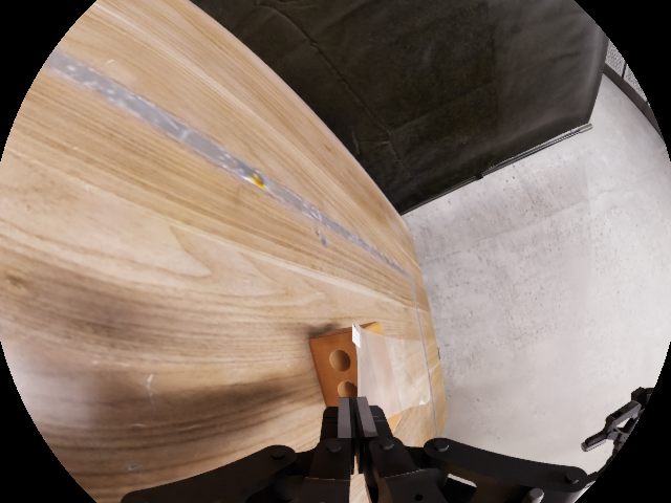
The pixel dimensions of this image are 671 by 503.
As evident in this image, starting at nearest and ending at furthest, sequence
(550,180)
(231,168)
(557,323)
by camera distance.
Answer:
(231,168)
(557,323)
(550,180)

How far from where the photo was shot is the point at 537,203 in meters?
0.650

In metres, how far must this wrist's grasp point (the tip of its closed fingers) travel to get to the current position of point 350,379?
0.077

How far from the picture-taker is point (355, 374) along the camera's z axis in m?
0.170

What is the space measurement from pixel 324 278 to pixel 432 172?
61.1cm

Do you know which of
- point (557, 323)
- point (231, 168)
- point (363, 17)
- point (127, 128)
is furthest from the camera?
point (557, 323)

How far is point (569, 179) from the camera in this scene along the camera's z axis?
0.578m

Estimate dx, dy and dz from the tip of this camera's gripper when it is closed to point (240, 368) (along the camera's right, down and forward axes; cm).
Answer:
(-6.8, -0.8, 3.3)

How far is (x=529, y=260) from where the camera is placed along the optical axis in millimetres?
629

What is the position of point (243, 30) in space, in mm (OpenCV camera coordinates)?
(-155, -374, 260)

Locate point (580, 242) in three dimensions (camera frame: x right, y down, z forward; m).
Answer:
(0.860, -0.031, 0.524)

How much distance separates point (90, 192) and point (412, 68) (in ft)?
1.654

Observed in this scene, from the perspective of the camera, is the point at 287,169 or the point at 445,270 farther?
the point at 445,270

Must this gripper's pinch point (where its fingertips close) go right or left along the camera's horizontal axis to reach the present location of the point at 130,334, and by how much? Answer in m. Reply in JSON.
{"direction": "left", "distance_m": 0.108}

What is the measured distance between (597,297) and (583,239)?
21.0cm

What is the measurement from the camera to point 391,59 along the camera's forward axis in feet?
1.088

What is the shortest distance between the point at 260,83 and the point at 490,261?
827 millimetres

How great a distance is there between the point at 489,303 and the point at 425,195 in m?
0.440

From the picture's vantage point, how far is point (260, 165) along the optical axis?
0.218 meters

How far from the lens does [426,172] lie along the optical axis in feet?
2.258

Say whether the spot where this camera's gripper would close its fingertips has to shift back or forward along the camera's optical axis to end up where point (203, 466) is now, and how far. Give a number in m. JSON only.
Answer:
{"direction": "back", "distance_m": 0.020}

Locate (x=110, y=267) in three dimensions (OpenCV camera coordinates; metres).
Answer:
(-0.111, 0.008, 0.081)

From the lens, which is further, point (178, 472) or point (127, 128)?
point (127, 128)

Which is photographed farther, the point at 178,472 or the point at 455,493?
the point at 178,472

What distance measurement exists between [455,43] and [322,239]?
1.469ft

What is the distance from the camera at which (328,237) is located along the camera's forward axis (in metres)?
0.294

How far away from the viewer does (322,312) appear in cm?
23.0
